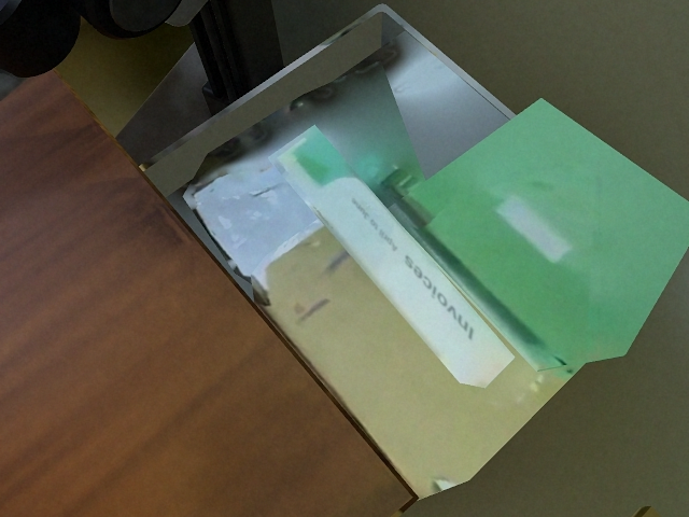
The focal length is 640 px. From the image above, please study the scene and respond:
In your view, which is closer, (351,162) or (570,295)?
(570,295)

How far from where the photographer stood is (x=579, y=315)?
0.541 meters

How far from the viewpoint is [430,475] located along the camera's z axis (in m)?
0.498

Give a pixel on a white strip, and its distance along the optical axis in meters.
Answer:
(382,233), 0.564 meters

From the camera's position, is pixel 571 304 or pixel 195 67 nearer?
pixel 571 304

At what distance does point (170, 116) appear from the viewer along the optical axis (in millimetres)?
1301

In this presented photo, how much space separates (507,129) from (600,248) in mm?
148

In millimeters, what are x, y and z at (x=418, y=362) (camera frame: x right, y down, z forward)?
(62, 87, 535)

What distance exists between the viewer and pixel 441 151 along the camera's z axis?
629 millimetres

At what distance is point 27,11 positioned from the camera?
30.4 centimetres

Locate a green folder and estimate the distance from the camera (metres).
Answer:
[576,233], 0.575 metres

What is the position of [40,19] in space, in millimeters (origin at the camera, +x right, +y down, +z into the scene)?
(-150, -117, 313)

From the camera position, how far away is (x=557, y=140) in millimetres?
620

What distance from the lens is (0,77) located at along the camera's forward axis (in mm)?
336

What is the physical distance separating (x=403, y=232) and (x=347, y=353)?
117mm

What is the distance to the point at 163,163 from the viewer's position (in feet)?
2.112

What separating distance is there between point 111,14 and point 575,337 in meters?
0.422

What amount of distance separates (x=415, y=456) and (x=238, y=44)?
0.773m

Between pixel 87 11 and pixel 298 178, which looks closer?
pixel 87 11
